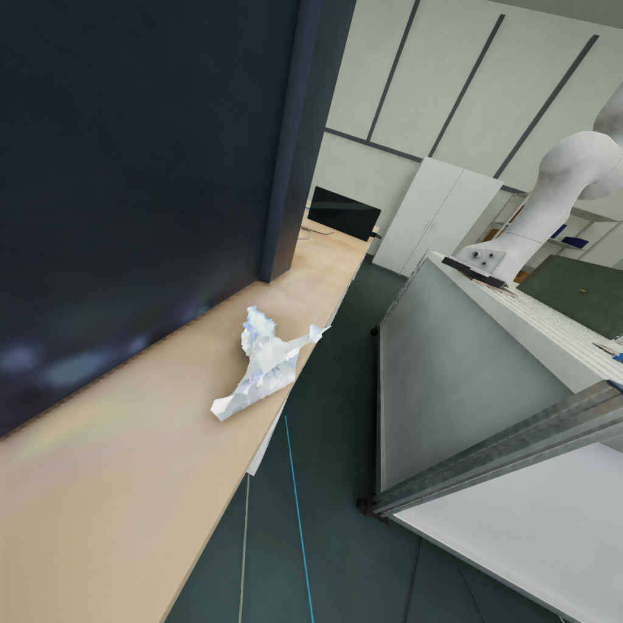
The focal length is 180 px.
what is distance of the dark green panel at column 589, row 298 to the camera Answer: approximately 60.2 cm
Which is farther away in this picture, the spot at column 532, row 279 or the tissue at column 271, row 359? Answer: the spot at column 532, row 279
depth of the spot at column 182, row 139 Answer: approximately 10.9 cm
